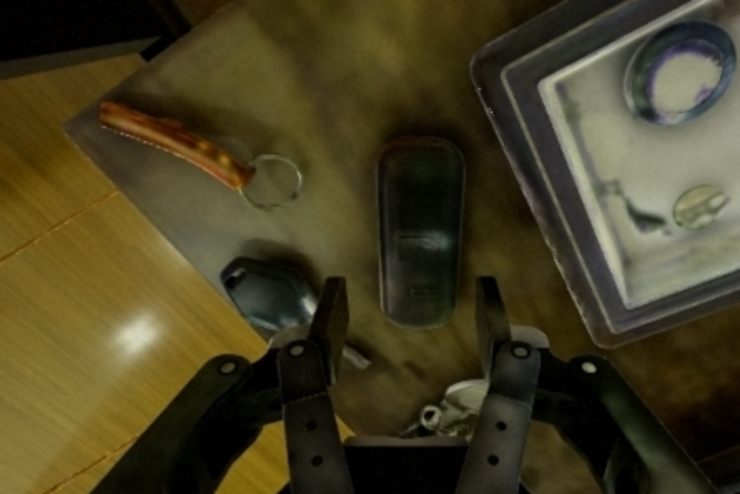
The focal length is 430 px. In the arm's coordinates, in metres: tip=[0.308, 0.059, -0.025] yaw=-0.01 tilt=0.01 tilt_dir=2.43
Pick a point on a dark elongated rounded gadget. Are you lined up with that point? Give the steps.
Dark elongated rounded gadget: at (431, 208)
Spot straight below the gripper: (412, 267)
Error right in the image ≈ 0.008 m
Error up in the image ≈ 0.028 m
Image right, in the arm's axes = (cos(yaw), sin(yaw)) = (cos(-0.01), sin(-0.01)) = (1.000, -0.010)
Image up, in the arm's axes = (-sin(yaw), cos(yaw)) = (0.010, 1.000)
Move = error right × image right + error up × image up = 0.008 × (1.000, -0.010) + 0.028 × (0.010, 1.000) = (0.008, 0.028) m
New position = tip + move = (0.308, 0.059) + (0.008, 0.028) = (0.316, 0.087) m
Distance to move = √(0.008² + 0.028²) = 0.029 m
Lined up (within 0.02 m)? 0.029 ≥ 0.02, so no
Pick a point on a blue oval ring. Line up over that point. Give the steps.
Blue oval ring: at (687, 77)
Spot straight below the gripper: (412, 267)
Error right in the image ≈ 0.096 m
Error up in the image ≈ 0.080 m
Image right, in the arm's axes = (cos(yaw), sin(yaw)) = (cos(-0.01), sin(-0.01)) = (1.000, -0.010)
Image up, in the arm's axes = (-sin(yaw), cos(yaw)) = (0.010, 1.000)
Move = error right × image right + error up × image up = 0.096 × (1.000, -0.010) + 0.080 × (0.010, 1.000) = (0.097, 0.079) m
New position = tip + move = (0.308, 0.059) + (0.097, 0.079) = (0.405, 0.138) m
Distance to move = √(0.097² + 0.079²) = 0.125 m
Lined up to begin with (within 0.02 m)? 0.125 ≥ 0.02, so no
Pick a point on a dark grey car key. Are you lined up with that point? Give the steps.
Dark grey car key: at (280, 298)
Spot straight below the gripper: (412, 267)
Error right in the image ≈ -0.061 m
Error up in the image ≈ -0.019 m
Image right, in the arm's axes = (cos(yaw), sin(yaw)) = (cos(-0.01), sin(-0.01)) = (1.000, -0.010)
Image up, in the arm's axes = (-sin(yaw), cos(yaw)) = (0.010, 1.000)
Move = error right × image right + error up × image up = -0.061 × (1.000, -0.010) + (-0.019) × (0.010, 1.000) = (-0.061, -0.018) m
New position = tip + move = (0.308, 0.059) + (-0.061, -0.018) = (0.247, 0.041) m
Distance to move = √((-0.061)² + (-0.018)²) = 0.064 m
Lined up (within 0.02 m)? 0.064 ≥ 0.02, so no
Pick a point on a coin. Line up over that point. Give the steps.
Coin: at (704, 208)
Spot straight below the gripper: (412, 267)
Error right in the image ≈ 0.123 m
Error up in the image ≈ 0.025 m
Image right, in the arm's axes = (cos(yaw), sin(yaw)) = (cos(-0.01), sin(-0.01)) = (1.000, -0.010)
Image up, in the arm's axes = (-sin(yaw), cos(yaw)) = (0.010, 1.000)
Move = error right × image right + error up × image up = 0.123 × (1.000, -0.010) + 0.025 × (0.010, 1.000) = (0.123, 0.024) m
New position = tip + move = (0.308, 0.059) + (0.123, 0.024) = (0.431, 0.083) m
Distance to move = √(0.123² + 0.024²) = 0.125 m
Lined up to begin with (within 0.02 m)? 0.125 ≥ 0.02, so no
